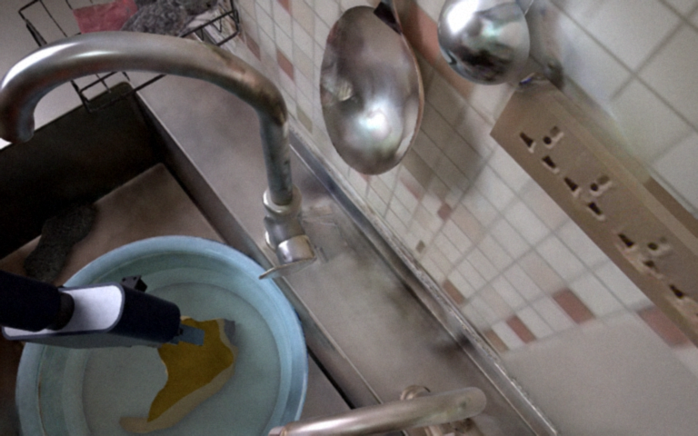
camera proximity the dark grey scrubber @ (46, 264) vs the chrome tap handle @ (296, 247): the chrome tap handle
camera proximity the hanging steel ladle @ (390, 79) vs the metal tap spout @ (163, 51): the metal tap spout
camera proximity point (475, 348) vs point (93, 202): point (475, 348)
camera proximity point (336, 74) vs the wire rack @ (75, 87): point (336, 74)
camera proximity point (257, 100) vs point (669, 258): point (669, 258)
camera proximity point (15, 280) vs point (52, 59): point (52, 59)
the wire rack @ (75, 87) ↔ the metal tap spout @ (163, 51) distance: 10.7 inches
